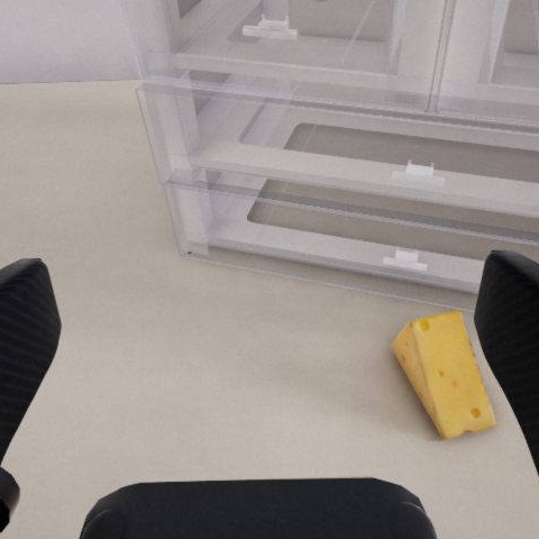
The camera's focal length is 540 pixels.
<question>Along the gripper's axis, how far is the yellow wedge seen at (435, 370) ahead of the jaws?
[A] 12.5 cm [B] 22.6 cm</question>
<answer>[A] 12.5 cm</answer>
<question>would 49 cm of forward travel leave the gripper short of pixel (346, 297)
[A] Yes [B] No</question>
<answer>[B] No</answer>
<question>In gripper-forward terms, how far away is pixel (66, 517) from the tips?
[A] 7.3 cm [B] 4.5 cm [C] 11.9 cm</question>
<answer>[A] 7.3 cm</answer>
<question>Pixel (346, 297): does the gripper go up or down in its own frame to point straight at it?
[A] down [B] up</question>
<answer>[A] down</answer>
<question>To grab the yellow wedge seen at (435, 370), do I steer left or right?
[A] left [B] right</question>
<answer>[B] right</answer>
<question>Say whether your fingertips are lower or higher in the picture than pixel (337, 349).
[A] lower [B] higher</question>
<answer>[B] higher</answer>
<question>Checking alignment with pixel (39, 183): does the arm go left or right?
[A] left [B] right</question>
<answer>[A] left</answer>
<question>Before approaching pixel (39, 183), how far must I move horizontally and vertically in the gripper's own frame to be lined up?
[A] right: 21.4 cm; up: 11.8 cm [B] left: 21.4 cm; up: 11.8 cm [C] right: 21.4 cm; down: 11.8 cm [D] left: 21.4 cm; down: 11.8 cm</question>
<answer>[D] left: 21.4 cm; down: 11.8 cm</answer>
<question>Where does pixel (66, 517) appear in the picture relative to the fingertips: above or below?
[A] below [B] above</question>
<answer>[A] below</answer>
